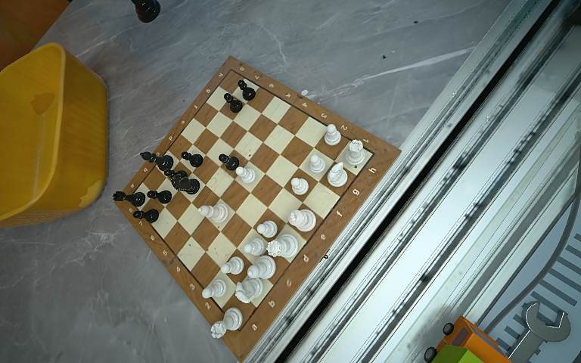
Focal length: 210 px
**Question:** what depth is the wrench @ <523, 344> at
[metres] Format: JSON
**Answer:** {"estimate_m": 0.152}

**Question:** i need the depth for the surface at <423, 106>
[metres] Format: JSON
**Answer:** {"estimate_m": 0.213}

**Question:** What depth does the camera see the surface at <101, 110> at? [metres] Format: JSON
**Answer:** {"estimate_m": 0.318}

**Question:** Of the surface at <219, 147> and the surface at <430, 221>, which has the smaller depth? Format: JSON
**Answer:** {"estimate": "surface at <430, 221>"}

